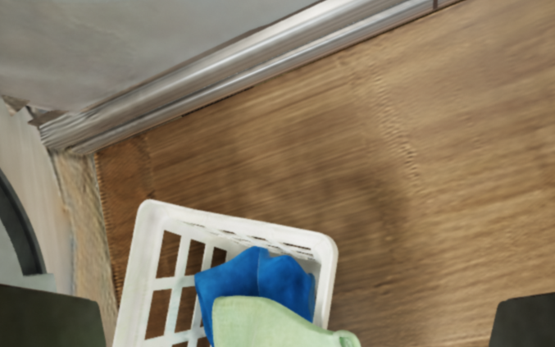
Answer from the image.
> Please compute the straight-line distance between pixel (442, 280) and the white basket at (159, 212). Give it in cm. Number only.
14.3
> Estimate depth: the white basket at (159, 212). Give it in cm. Number only.
22.0
> Estimate depth: pixel (431, 15). Give it in cm. Number only.
22.8
> Report the depth value at pixel (473, 196). Give it in cm. Number only.
21.3
> the depth at pixel (442, 280)? Give it in cm. Number only.
21.6
